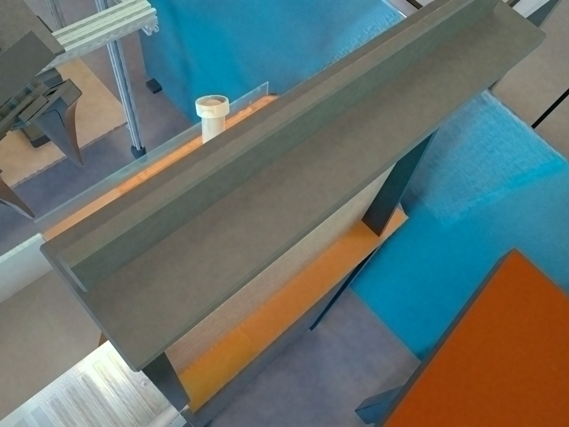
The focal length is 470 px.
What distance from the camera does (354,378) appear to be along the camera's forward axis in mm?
1095

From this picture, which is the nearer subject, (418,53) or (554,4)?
(418,53)

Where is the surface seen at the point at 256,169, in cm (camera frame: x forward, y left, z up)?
(24.6, 1.5, 2.3)

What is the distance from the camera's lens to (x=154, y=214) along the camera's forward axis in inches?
7.96

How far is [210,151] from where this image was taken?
0.256 meters

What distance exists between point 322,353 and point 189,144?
2.118ft

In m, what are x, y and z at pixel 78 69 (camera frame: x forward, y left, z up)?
(1.178, 0.510, 0.356)

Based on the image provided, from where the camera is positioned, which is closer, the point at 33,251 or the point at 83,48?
the point at 33,251

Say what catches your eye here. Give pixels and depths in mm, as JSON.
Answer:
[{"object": "ring", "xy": [223, 106], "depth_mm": 562}]

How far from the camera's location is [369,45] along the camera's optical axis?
0.309m

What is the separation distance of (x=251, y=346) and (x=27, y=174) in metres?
0.736

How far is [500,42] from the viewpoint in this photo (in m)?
0.327

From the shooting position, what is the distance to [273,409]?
1044mm

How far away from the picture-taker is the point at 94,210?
0.623m

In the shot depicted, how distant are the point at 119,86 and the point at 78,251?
35.97 inches

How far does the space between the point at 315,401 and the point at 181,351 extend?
695 mm

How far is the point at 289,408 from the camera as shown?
104.8 centimetres

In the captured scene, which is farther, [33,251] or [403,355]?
[403,355]
